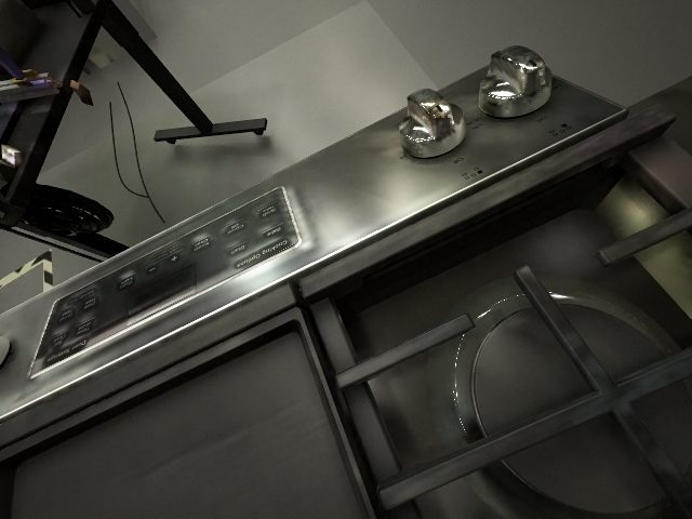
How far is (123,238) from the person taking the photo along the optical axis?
1.53m

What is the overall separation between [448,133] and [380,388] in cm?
19.6

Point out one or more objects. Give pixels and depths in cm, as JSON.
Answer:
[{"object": "stove knob", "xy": [513, 82], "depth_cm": 23.8}]

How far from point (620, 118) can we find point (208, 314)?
325 millimetres

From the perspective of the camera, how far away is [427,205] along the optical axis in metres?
0.23

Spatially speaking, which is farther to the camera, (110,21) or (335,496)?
(110,21)

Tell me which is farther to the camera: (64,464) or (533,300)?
(64,464)

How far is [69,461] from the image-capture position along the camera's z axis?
208 millimetres

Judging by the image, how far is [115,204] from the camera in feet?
5.33

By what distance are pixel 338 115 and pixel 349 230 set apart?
142.2cm

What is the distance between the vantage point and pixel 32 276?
5.194 feet

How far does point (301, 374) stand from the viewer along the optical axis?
0.19 m

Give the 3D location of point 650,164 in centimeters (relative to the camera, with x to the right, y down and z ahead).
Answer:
(19.0, -5.9, 19.8)

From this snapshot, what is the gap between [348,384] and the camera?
0.18 metres

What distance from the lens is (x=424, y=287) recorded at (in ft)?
0.83

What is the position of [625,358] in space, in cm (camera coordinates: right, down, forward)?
(16.1, 5.7, 18.3)

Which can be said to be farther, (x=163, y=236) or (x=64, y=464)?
(x=163, y=236)

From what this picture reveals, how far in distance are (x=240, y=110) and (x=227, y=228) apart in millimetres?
1622
